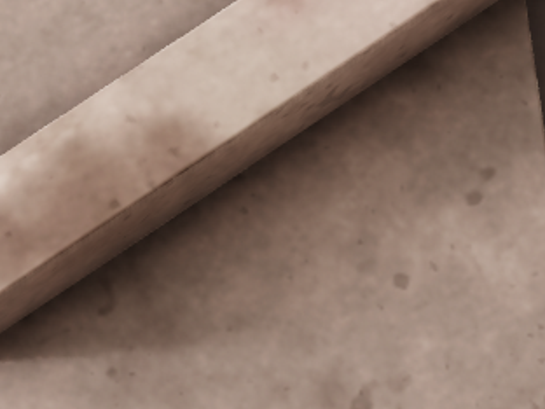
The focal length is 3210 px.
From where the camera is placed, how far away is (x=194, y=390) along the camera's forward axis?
43.3cm

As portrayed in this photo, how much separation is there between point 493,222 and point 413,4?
1.27 inches

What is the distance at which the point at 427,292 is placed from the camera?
43.7 cm

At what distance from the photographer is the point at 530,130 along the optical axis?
0.45 m

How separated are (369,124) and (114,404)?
0.174 feet

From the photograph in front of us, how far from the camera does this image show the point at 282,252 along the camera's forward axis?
439 millimetres

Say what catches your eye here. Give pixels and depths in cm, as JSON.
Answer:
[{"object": "short rectangular block", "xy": [147, 112], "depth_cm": 42.9}]

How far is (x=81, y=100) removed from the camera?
1.465ft

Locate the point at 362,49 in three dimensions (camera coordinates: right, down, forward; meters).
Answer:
(0.012, -0.021, 0.432)

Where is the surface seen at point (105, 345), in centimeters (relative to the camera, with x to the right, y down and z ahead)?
(-2.3, 1.9, 43.5)

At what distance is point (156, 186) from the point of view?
42.6 centimetres

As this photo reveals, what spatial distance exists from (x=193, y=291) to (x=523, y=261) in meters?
0.04

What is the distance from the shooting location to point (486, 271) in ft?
1.44

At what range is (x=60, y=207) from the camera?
16.72 inches
